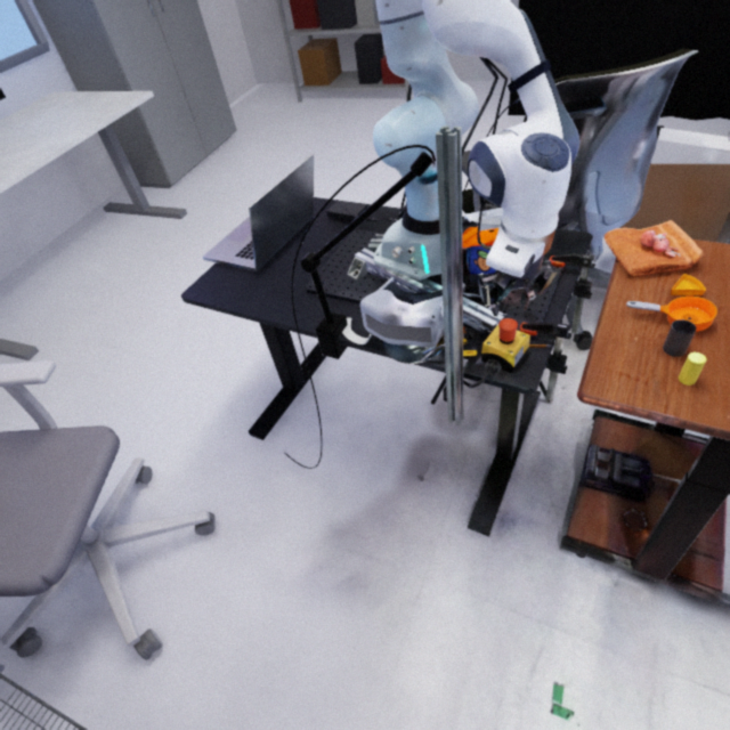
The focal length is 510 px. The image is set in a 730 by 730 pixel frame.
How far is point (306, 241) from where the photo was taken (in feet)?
5.11

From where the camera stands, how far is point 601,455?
1.63m

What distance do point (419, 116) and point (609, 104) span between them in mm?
704

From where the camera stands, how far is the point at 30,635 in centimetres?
150.6

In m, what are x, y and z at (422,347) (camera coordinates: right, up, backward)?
(0.127, 0.039, -1.126)

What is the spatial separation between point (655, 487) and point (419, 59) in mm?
1375

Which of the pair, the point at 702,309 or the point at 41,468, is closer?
the point at 702,309

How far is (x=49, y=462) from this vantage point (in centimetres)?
138.7

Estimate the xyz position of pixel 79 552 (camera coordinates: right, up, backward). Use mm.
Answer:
(-868, -570, -1552)

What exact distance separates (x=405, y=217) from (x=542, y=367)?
46.7cm

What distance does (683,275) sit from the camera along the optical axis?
116.2 centimetres

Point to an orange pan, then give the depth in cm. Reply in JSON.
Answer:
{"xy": [674, 310], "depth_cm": 110.6}

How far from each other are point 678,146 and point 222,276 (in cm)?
209.0

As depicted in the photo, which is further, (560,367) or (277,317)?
(277,317)

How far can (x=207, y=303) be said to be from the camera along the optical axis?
140.4cm

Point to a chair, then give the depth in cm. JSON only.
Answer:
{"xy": [32, 496], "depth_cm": 131.6}

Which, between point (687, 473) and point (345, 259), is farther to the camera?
point (345, 259)

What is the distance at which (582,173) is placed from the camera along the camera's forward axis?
1.54 meters

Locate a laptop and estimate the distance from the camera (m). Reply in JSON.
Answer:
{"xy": [291, 207], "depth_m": 1.490}

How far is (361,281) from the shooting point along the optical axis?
4.447 feet
